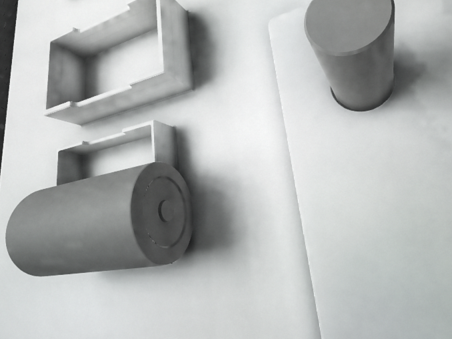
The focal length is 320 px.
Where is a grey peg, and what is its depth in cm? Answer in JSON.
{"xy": [346, 57], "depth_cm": 5.8}
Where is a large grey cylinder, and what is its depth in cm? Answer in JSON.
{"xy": [69, 241], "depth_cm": 9.9}
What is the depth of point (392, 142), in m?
0.08
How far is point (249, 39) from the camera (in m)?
0.13
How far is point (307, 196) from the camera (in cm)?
9.0
